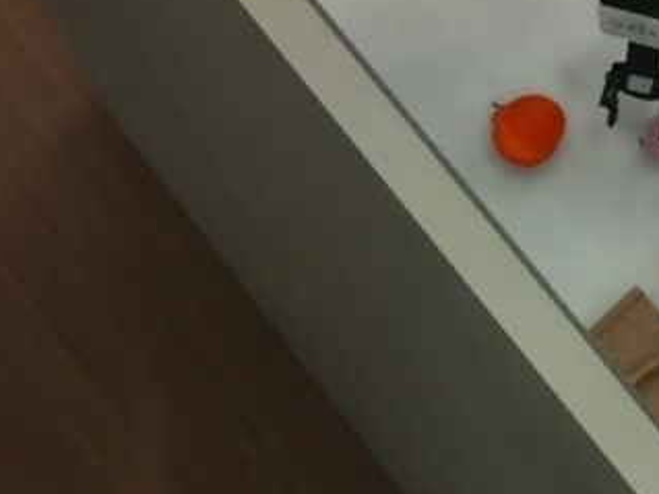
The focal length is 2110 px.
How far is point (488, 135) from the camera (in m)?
2.708
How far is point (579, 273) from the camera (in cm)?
265.1
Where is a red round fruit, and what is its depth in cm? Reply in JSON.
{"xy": [529, 122], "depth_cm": 265.0}
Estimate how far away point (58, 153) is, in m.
3.558
